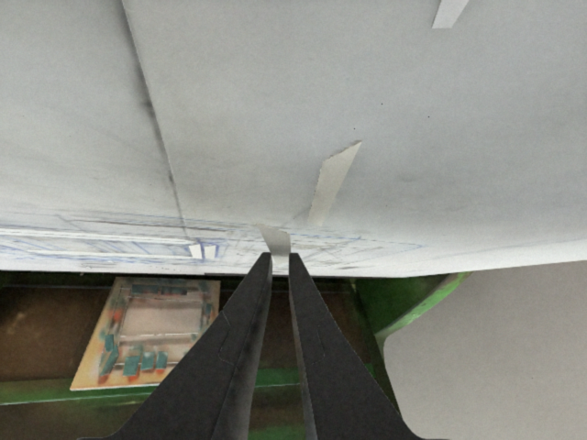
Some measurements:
| the off-white strip at pixel [278, 240] camera depth (inches) | 4 |
| distance the off-white strip at pixel [278, 240] to the spot at pixel [539, 193] (inches) | 4 |
| estimated 3D distance, the spot at pixel [162, 147] to the white strip at pixel [443, 17] (inches) | 3 |
| the spot at pixel [162, 147] distance from lens (inches) | 3 |
| estimated depth of the spot at pixel [452, 381] (inches) | 46 |
